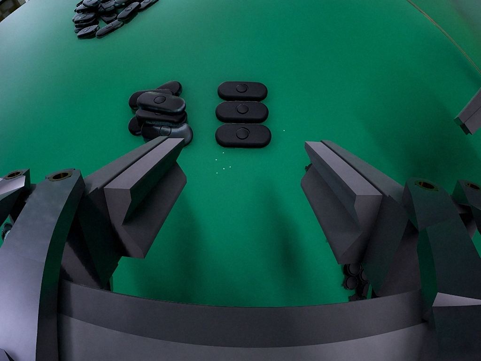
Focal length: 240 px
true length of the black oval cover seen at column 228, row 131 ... 1.8 inches
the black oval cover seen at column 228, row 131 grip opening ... 0.8 inches
